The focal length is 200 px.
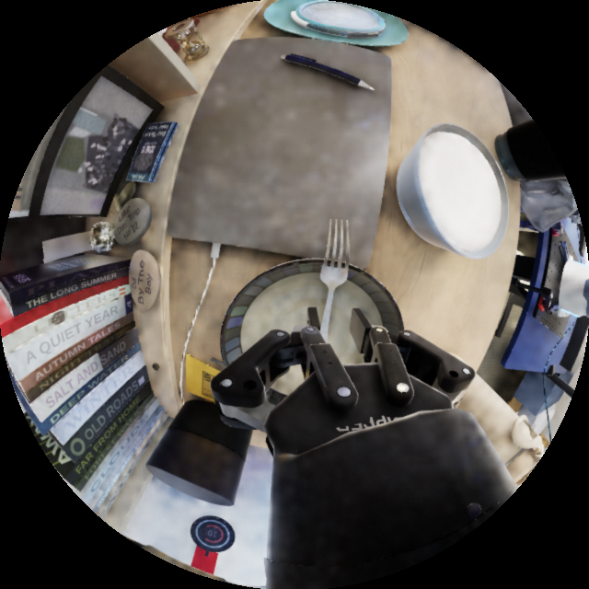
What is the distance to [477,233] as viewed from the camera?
5.99 inches

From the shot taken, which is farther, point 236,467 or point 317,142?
point 236,467

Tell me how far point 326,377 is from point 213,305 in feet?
0.720

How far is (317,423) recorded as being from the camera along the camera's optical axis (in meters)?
0.062

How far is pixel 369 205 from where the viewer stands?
0.658 ft

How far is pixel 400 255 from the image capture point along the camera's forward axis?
0.756ft

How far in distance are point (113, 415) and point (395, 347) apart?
36.8cm

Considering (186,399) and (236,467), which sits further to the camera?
(186,399)

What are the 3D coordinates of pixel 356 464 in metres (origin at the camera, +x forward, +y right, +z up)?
(0.030, 0.013, -0.034)

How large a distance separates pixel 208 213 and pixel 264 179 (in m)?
0.076

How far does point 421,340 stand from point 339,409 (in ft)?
0.253

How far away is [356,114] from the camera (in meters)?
0.170

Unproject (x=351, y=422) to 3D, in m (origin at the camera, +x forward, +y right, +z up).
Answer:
(0.062, 0.020, -0.046)

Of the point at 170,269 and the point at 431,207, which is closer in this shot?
the point at 431,207

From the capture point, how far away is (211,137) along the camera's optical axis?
184 millimetres

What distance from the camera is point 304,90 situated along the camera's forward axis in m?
0.163

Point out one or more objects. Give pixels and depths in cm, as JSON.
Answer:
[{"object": "long summer book", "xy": [119, 272], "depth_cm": 21.0}, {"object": "black speaker", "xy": [208, 444], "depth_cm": 22.1}, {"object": "silver utensil", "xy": [332, 282], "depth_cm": 18.6}, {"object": "round container", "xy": [455, 184], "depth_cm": 14.2}, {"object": "quiet year book", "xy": [70, 336], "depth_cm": 12.8}]

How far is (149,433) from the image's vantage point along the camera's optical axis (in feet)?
0.802
